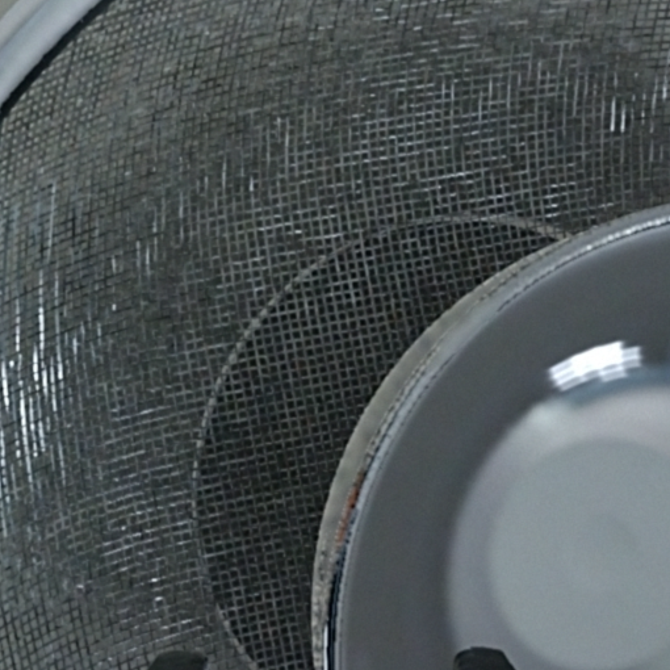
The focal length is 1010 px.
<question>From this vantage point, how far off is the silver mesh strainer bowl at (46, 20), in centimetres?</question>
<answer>11.9 cm</answer>
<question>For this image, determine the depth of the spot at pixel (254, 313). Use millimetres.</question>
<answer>207 mm</answer>
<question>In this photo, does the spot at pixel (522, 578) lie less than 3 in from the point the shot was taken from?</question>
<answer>nope</answer>
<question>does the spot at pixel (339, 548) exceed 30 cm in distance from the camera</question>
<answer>nope</answer>
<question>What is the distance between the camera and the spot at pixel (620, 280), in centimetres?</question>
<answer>18.1 cm</answer>
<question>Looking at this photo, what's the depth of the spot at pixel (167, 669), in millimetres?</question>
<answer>111 mm</answer>
